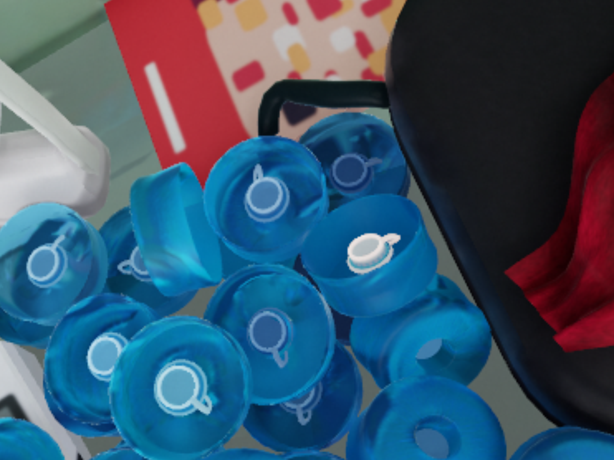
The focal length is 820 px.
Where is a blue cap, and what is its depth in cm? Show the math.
Position in the image: (191, 409)
Opposite edges: (118, 430), (241, 347)
Size in the image = sqrt((241 - 118)^2 + (430 - 347)^2) = 148 px
Actual size: about 6.0 cm
Depth = focal length * actual size / size in the image = 820 * 6.0 / 148 = 33.2 cm
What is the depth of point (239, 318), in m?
0.38
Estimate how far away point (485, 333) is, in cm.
34.3
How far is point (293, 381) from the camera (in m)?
0.36
